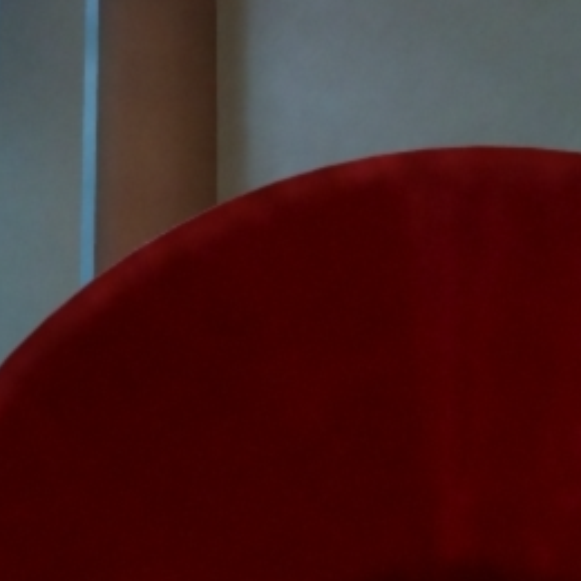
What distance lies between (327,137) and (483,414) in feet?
1.972

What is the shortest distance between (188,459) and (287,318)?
0.052 ft

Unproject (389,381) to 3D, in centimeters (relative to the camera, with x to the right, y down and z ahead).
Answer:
(0.8, 0.7, 13.7)

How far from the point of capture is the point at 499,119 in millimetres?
580

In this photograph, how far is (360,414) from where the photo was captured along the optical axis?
0.462 feet

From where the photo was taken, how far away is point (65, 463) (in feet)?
0.388

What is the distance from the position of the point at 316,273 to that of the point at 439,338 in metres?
0.016

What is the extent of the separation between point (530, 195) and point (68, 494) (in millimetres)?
38

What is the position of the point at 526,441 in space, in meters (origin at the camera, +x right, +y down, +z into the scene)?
(0.020, 0.013, 0.147)

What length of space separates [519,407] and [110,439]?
0.037 metres

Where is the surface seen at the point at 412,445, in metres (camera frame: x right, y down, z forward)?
(0.011, 0.013, 0.149)

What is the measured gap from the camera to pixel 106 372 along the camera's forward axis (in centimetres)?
11.5

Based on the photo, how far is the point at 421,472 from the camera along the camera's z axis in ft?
0.506

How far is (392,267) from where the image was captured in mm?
121

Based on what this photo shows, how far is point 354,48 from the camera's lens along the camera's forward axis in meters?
0.717

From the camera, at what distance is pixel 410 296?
0.125 m

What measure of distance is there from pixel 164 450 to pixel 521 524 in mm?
49

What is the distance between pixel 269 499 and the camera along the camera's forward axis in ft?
0.483
